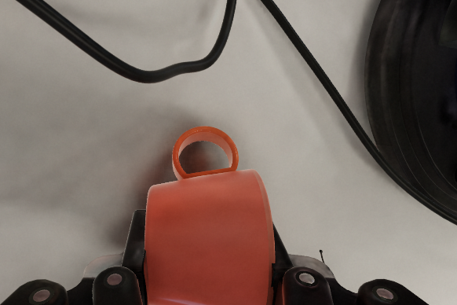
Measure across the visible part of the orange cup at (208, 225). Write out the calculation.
Physical size: about 4.1 cm
Edges: (145, 222), (273, 230)
Size in the image = sqrt((273 - 145)^2 + (230 - 222)^2) = 128 px
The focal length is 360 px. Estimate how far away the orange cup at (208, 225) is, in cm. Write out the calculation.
Distance = focal length * physical size / size in the image = 360 * 4.1 / 128 = 11.5 cm
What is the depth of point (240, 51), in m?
0.16
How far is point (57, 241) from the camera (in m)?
0.15
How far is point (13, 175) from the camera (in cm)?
14.4
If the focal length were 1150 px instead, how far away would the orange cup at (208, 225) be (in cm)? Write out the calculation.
Distance = focal length * physical size / size in the image = 1150 * 4.1 / 128 = 36.8 cm
